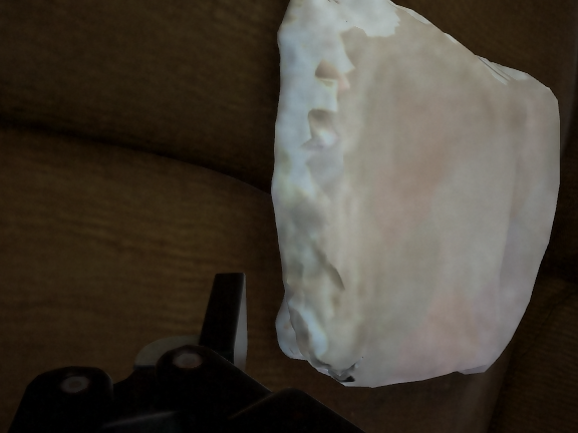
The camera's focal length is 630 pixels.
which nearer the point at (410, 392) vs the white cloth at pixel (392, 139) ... white cloth at pixel (392, 139)
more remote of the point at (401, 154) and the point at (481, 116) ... point at (481, 116)
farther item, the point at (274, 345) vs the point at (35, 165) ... point at (274, 345)
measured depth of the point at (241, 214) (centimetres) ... 22
